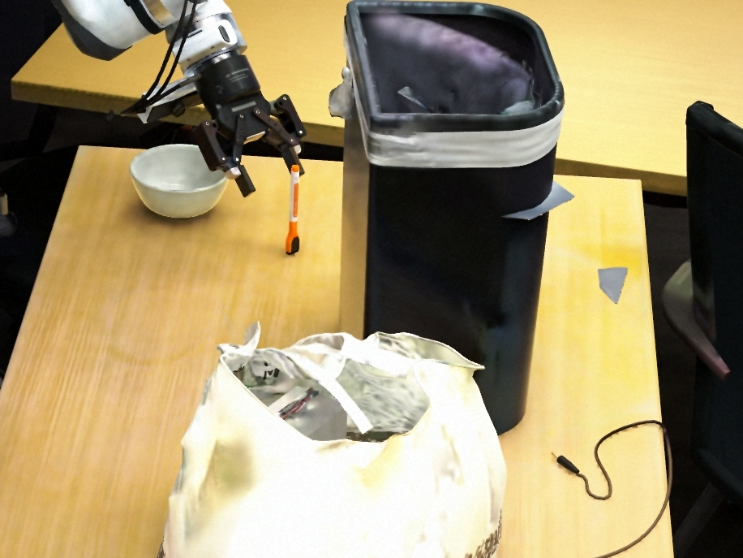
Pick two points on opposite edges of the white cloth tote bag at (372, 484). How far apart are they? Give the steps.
Physical size: about 33.2 cm
Opposite edges: (179, 471), (504, 494)
Apparent size = sqrt((504 - 179)^2 + (494 - 471)^2) = 326 px
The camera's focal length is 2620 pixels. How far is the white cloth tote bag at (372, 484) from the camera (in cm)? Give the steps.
Distance from the camera = focal length * physical size / apparent size = 2620 * 33.2 / 326 = 266.8 cm
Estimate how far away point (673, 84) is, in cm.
377.7
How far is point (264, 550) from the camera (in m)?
2.509
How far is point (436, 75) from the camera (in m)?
3.025
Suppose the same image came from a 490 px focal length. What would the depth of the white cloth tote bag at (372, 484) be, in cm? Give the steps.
Distance from the camera = focal length * physical size / apparent size = 490 * 33.2 / 326 = 49.9 cm
